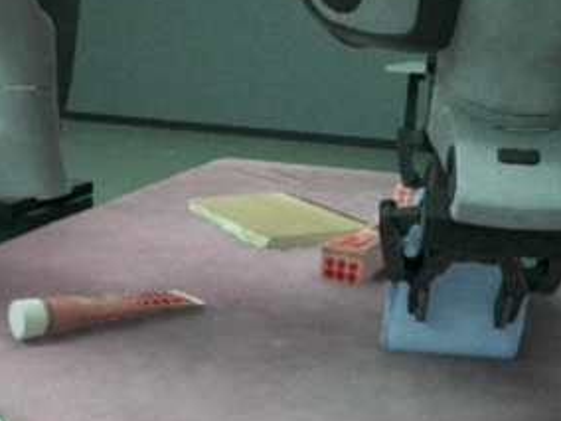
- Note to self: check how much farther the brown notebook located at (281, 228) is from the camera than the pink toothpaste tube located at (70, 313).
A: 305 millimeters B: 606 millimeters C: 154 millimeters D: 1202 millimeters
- A
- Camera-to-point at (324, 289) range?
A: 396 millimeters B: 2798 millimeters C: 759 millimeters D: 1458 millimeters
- C
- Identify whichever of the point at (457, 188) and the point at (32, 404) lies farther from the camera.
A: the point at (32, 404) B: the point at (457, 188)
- A
